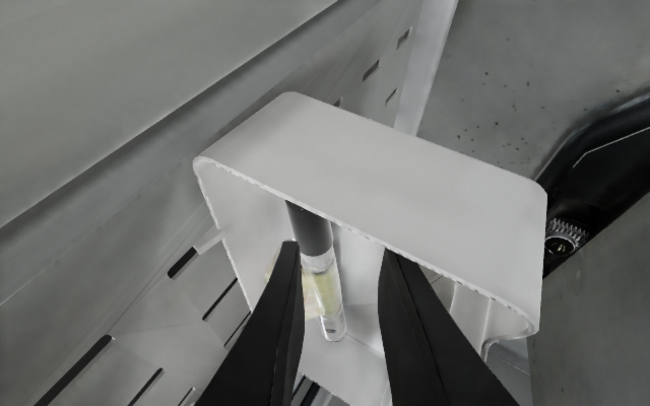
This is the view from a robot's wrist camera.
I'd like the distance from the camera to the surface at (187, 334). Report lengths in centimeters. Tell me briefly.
Maybe 12.8 centimeters.
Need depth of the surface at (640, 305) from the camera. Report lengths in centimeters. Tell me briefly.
About 41.7 centimeters from the camera.
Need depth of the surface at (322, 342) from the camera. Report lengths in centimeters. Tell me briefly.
Roughly 24.0 centimeters from the viewpoint.
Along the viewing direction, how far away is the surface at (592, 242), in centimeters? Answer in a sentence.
It's roughly 54.5 centimeters from the lens.
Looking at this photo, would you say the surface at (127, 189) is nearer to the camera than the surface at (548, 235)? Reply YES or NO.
YES.
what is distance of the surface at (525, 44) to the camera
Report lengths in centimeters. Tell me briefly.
About 55.8 centimeters.
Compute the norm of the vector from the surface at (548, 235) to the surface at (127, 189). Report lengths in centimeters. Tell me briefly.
About 68.9 centimeters, straight-line.
